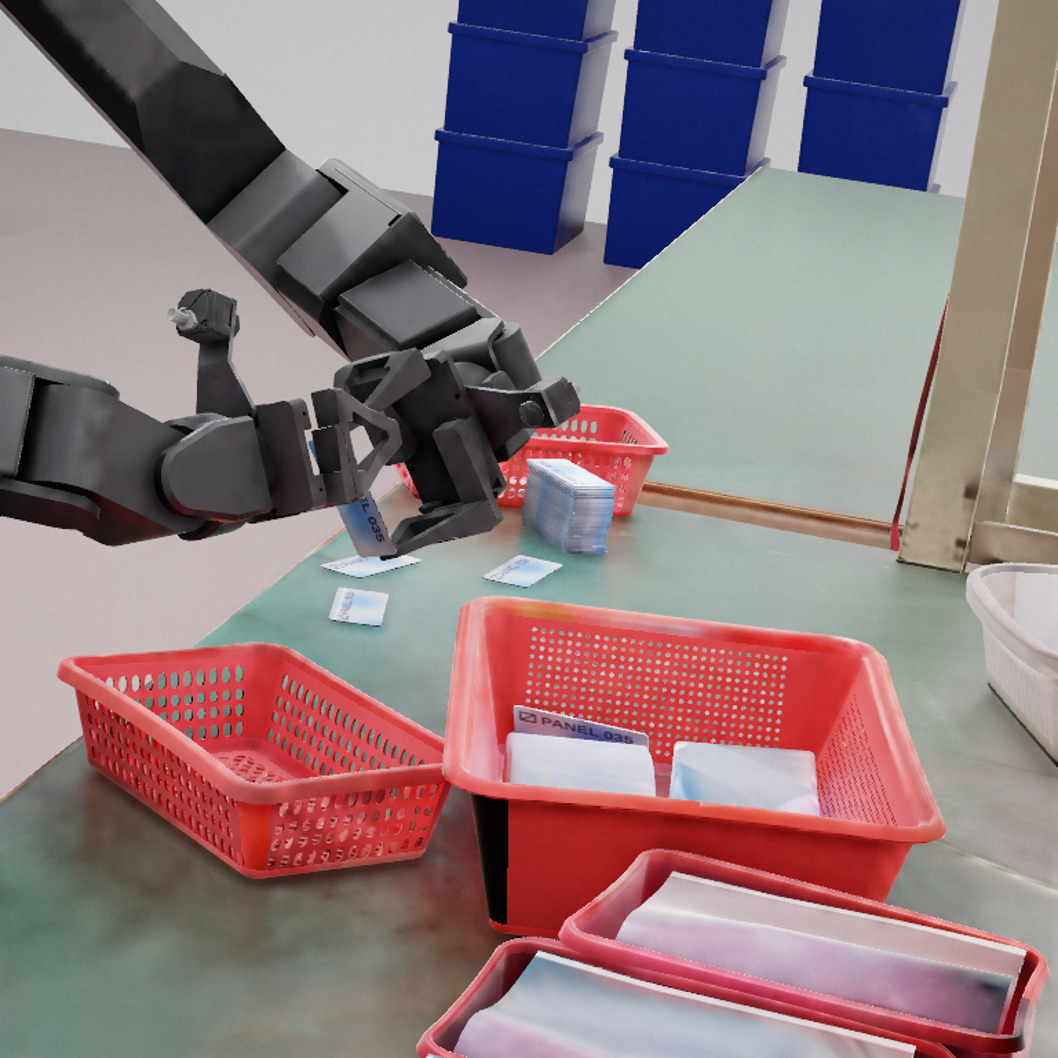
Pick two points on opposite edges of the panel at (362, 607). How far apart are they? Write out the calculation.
Real size ≈ 3.5 cm
Opposite edges: (333, 603), (384, 610)
Size in pixels = sqrt((384 - 333)^2 + (610 - 603)^2) = 51 px
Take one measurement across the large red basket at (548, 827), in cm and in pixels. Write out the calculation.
Real size ≈ 25.5 cm
Opposite edges: (443, 758), (940, 813)
Size in pixels = sqrt((940 - 443)^2 + (813 - 758)^2) = 500 px
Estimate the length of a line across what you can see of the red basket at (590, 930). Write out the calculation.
Real size ≈ 20.9 cm
Opposite edges: (602, 892), (1035, 1012)
Size in pixels = sqrt((1035 - 602)^2 + (1012 - 892)^2) = 449 px
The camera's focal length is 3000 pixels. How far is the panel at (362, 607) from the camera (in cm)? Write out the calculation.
Distance from the camera = focal length * real size / size in pixels = 3000 * 3.5 / 51 = 205.9 cm
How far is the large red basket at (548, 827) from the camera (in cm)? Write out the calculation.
Distance from the camera = focal length * real size / size in pixels = 3000 * 25.5 / 500 = 153.0 cm
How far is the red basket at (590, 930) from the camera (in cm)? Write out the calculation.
Distance from the camera = focal length * real size / size in pixels = 3000 * 20.9 / 449 = 139.6 cm
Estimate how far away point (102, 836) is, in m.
1.59
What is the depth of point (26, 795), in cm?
164.0
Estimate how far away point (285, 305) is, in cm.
223.3
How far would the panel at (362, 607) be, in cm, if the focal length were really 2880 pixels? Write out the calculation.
Distance from the camera = focal length * real size / size in pixels = 2880 * 3.5 / 51 = 197.6 cm
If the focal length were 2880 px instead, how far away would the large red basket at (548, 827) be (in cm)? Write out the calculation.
Distance from the camera = focal length * real size / size in pixels = 2880 * 25.5 / 500 = 146.9 cm
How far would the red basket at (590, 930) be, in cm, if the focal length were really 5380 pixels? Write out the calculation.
Distance from the camera = focal length * real size / size in pixels = 5380 * 20.9 / 449 = 250.4 cm
